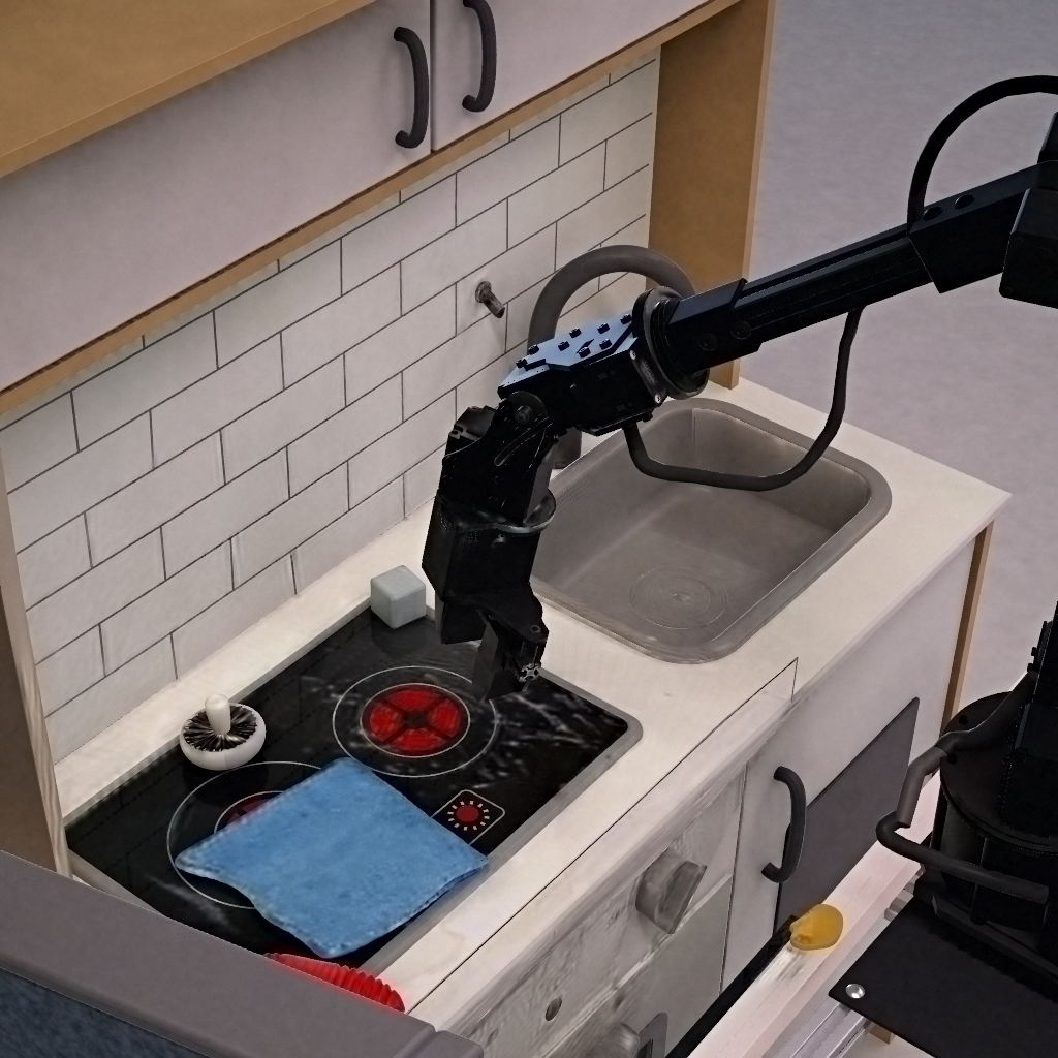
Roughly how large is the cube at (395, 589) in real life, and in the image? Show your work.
Actual size ≈ 3.2 cm
Edge pixels: (387, 571), (409, 621)
Size in pixels = √((409 − 387)² + (621 − 571)²) = 55 px
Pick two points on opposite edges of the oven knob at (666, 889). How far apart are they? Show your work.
Actual size ≈ 4.0 cm
Edge pixels: (651, 921), (683, 855)
Size in pixels = √((683 − 651)² + (921 − 855)²) = 73 px
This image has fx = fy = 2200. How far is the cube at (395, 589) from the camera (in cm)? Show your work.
Distance from the camera = focal length × actual size / size in pixels = 2200 × 3.2 / 55 = 128.0 cm
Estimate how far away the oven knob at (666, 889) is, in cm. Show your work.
Distance from the camera = focal length × actual size / size in pixels = 2200 × 4.0 / 73 = 120.5 cm
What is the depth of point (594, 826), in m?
1.170
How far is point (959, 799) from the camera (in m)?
1.003
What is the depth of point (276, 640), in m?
1.284
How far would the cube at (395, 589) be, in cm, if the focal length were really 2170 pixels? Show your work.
Distance from the camera = focal length × actual size / size in pixels = 2170 × 3.2 / 55 = 126.3 cm
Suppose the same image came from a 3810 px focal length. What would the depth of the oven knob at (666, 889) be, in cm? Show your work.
Distance from the camera = focal length × actual size / size in pixels = 3810 × 4.0 / 73 = 208.8 cm
